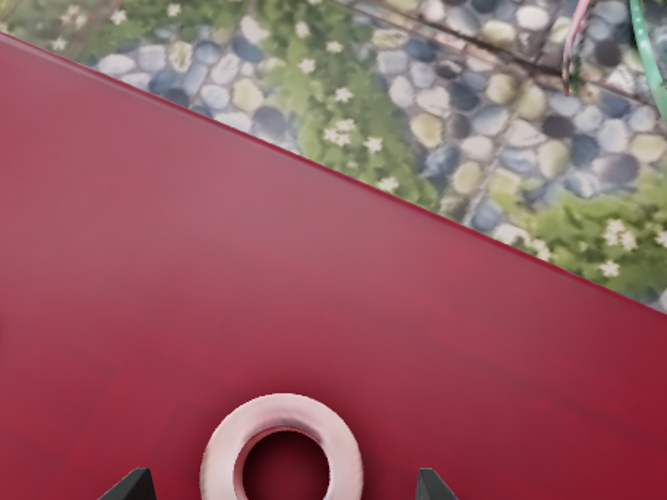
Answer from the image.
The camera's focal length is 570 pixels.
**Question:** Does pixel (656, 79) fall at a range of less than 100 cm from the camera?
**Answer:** Yes.

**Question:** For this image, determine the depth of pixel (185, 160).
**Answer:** The depth at pixel (185, 160) is 20.4 cm.

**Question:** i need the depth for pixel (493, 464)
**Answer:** Pixel (493, 464) is at a depth of 16.7 cm.

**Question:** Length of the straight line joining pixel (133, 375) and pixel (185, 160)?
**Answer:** The actual distance between pixel (133, 375) and pixel (185, 160) is close to 7.7 cm.

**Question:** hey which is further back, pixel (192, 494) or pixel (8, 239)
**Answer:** Checking pixel (192, 494) against pixel (8, 239), the farther from the camera turns out to be pixel (8, 239).

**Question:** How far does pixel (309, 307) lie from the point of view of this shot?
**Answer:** The z-distance from the camera to pixel (309, 307) is 18.5 cm.

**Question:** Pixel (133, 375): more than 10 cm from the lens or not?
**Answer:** Yes.

